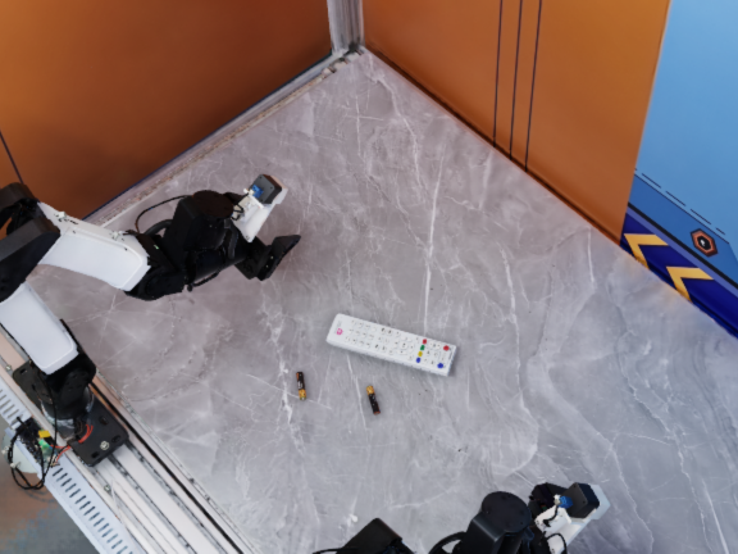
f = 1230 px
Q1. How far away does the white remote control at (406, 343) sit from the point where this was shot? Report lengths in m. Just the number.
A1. 1.8

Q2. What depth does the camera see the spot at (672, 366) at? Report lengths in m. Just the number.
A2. 1.8

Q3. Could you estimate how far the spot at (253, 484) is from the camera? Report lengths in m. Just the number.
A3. 1.7

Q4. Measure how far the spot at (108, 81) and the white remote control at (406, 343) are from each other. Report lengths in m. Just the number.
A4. 0.6

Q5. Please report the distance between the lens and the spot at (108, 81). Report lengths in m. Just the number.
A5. 1.8

